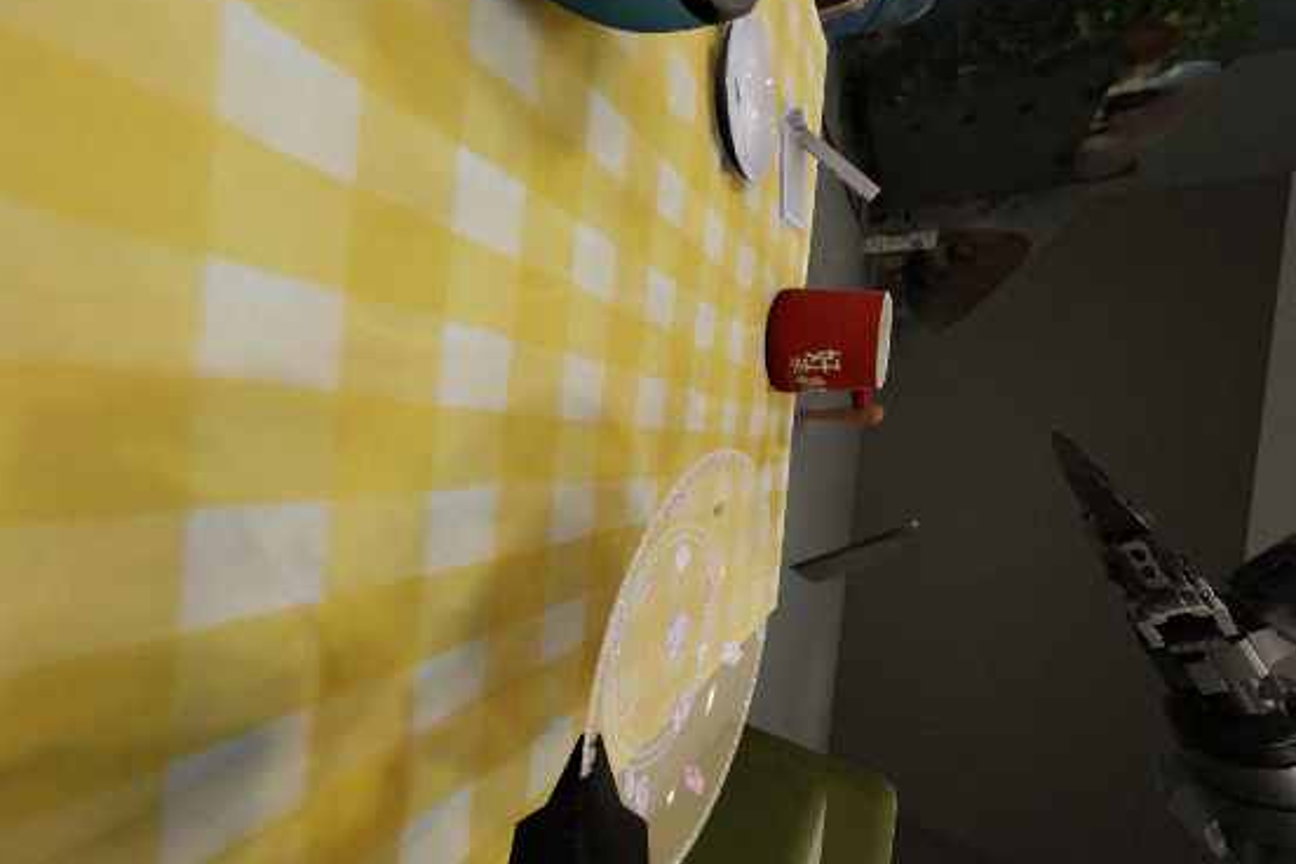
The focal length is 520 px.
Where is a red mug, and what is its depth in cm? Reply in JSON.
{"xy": [837, 343], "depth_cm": 39.9}
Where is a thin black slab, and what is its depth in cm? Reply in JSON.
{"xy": [858, 552], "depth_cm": 38.3}
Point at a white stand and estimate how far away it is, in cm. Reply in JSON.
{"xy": [790, 153], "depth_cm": 43.3}
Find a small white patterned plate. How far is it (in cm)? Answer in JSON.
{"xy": [757, 106], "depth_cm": 35.5}
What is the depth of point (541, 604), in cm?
21.2
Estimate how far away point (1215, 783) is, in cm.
31.5
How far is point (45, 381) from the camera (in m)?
0.089
